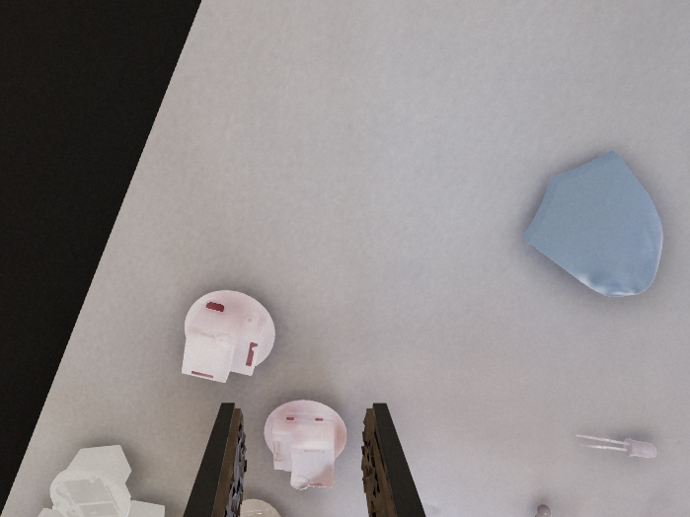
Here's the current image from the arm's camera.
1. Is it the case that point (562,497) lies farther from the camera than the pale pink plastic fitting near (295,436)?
yep
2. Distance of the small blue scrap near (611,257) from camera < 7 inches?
yep
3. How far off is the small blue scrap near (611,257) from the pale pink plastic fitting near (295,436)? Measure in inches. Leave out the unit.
4.2
